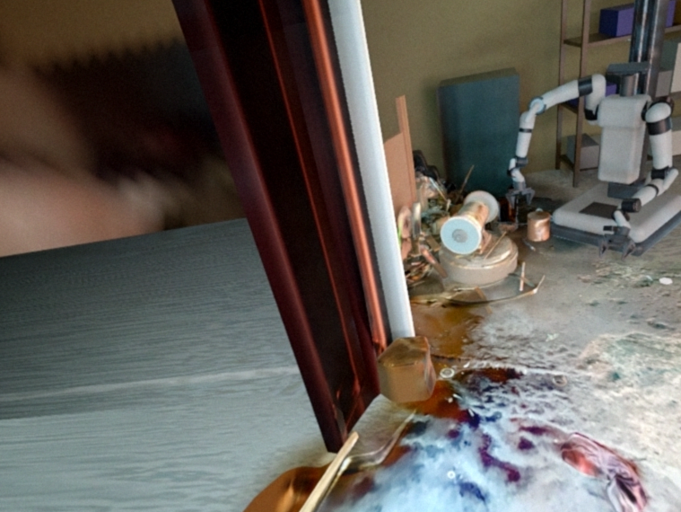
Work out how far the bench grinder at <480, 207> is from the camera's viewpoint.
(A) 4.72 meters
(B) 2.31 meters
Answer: (B)
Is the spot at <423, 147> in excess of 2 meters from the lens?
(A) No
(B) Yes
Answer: (B)
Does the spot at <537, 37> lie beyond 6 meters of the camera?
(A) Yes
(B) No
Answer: (B)
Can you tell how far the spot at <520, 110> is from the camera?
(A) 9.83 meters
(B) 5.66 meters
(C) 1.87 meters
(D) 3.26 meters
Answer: (D)
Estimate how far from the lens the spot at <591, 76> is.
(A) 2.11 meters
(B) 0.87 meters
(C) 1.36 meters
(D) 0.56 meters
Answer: (A)
